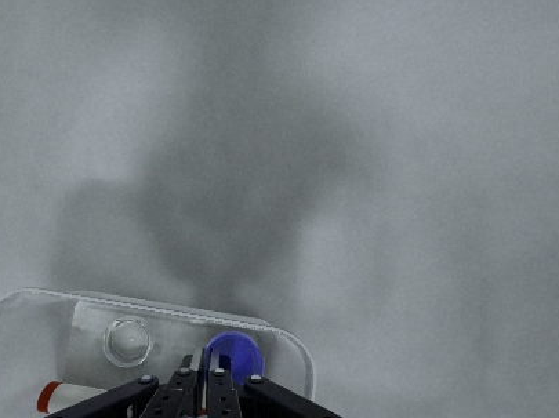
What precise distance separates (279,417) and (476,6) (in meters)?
0.303

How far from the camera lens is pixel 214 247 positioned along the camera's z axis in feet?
0.582

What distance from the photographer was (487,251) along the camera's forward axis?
8.55 inches

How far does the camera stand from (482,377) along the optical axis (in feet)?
0.660

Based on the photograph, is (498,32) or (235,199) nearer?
(235,199)

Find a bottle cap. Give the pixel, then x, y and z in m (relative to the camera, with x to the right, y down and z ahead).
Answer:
(130, 344), at (-0.105, 0.094, 0.150)

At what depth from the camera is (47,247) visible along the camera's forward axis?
152 millimetres

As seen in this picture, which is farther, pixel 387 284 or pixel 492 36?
pixel 492 36

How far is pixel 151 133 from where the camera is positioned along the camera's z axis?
182 mm

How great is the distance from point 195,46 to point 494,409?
0.333 m

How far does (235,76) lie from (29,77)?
0.500 ft

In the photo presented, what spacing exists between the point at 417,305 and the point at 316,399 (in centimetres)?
9.6

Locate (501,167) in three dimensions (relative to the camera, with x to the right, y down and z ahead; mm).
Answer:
(148, -24, 230)

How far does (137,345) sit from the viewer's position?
0.495 feet

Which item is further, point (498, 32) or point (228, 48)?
point (498, 32)

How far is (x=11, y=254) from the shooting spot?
14.6cm

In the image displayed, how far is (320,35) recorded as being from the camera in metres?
0.220

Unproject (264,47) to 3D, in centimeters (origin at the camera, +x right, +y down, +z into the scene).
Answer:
(-1.8, -11.5, 20.9)
